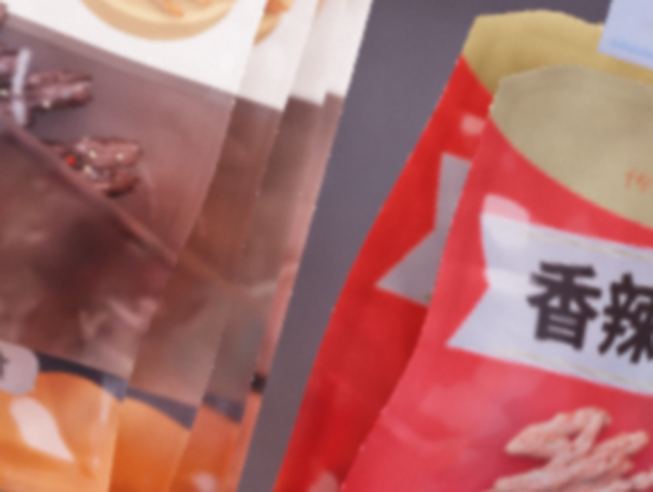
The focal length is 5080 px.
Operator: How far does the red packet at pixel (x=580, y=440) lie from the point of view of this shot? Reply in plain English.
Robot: The red packet at pixel (x=580, y=440) has a depth from the camera of 1.52 m.
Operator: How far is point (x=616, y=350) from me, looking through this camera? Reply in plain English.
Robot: The image puts point (x=616, y=350) at a depth of 1.52 m.
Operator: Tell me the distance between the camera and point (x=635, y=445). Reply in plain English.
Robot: The camera's distance to point (x=635, y=445) comes out to 1.53 m.
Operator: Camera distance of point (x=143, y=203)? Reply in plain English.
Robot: Point (x=143, y=203) is at a depth of 1.61 m.
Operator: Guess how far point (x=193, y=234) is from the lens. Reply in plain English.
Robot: From the lens, point (x=193, y=234) is about 1.65 m away.
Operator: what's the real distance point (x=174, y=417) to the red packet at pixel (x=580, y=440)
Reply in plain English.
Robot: The actual distance between point (x=174, y=417) and the red packet at pixel (x=580, y=440) is close to 0.19 m.
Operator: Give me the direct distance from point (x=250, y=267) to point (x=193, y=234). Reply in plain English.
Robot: Point (x=193, y=234) lies at a distance from point (x=250, y=267) of about 0.04 m.
